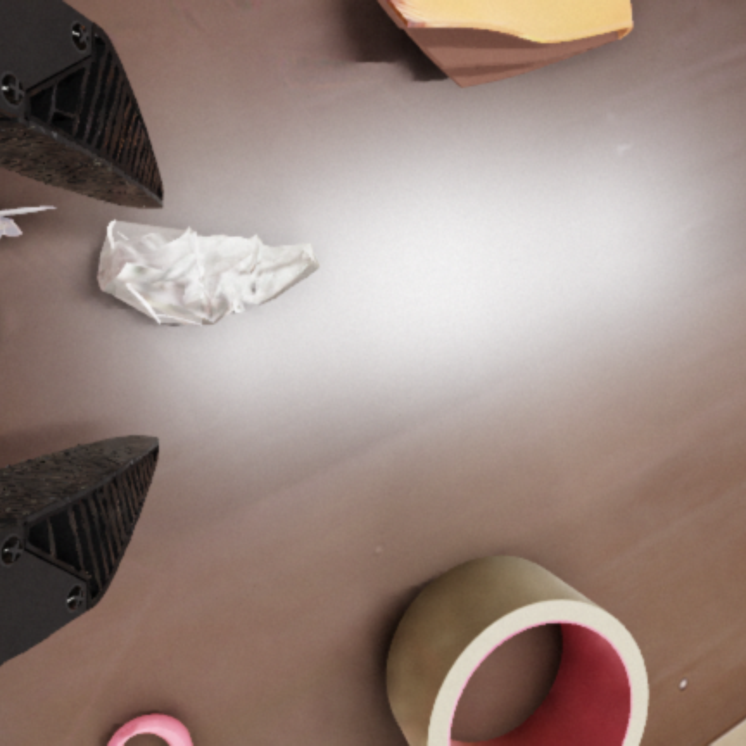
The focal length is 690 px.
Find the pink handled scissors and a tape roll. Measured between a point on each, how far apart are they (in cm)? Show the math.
Pink handled scissors: pixel (154, 722), depth: about 25.1 cm
Tape roll: pixel (598, 691), depth: about 28.7 cm
Offset in the image plane: about 17.1 cm
Depth offset = 28.7 - 25.1 = 3.6 cm
Distance = sqrt(offset in the image plane^2 + depth offset^2) = sqrt(17.1^2 + 3.6^2) = 17.5 cm
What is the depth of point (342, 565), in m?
0.278
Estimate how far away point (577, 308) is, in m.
0.303
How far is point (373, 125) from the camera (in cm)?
26.7
